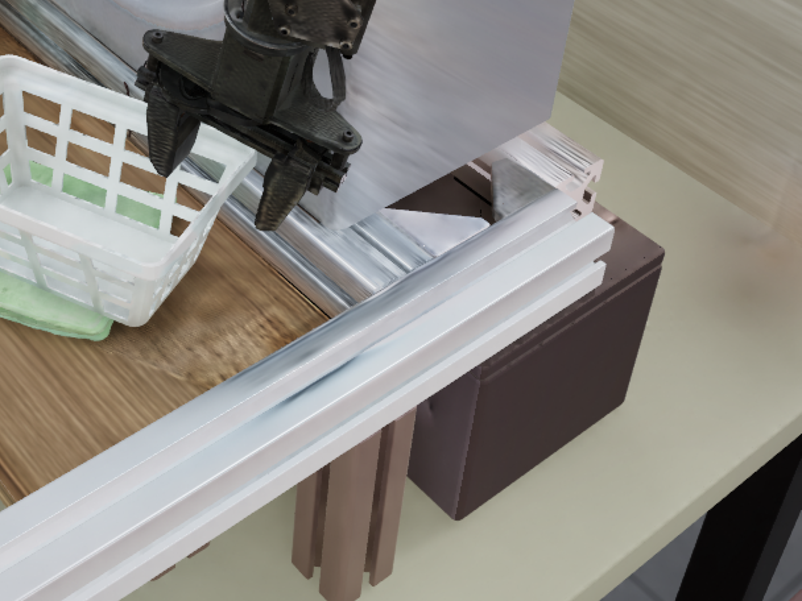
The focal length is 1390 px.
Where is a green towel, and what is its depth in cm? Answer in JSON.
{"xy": [54, 311], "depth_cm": 65.7}
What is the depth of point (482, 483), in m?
0.728
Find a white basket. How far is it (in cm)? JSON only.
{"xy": [41, 229], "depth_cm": 60.7}
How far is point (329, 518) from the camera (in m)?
0.662
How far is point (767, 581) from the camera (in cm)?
109.3
